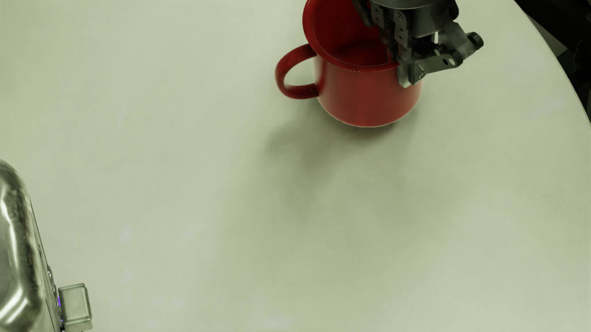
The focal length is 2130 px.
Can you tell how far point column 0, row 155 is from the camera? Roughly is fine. 1.6 metres.
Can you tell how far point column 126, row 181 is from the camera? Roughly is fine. 1.6 metres.
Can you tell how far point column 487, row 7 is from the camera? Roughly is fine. 1.6 metres.
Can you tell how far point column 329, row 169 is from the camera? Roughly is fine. 1.6 metres.
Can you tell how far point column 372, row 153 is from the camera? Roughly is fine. 1.6 metres.
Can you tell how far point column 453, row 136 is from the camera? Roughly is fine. 1.6 metres.
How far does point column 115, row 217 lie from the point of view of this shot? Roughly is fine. About 1.5 metres.
